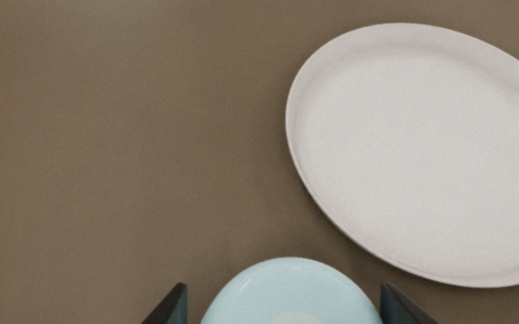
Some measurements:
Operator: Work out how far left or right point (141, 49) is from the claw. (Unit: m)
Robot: left: 0.092 meters
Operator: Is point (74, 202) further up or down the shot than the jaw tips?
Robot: up
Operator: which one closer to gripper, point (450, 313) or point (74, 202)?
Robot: point (450, 313)
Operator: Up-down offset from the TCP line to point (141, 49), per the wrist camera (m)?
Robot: up: 0.105 meters
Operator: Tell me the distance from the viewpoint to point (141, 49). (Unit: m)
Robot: 0.266 meters
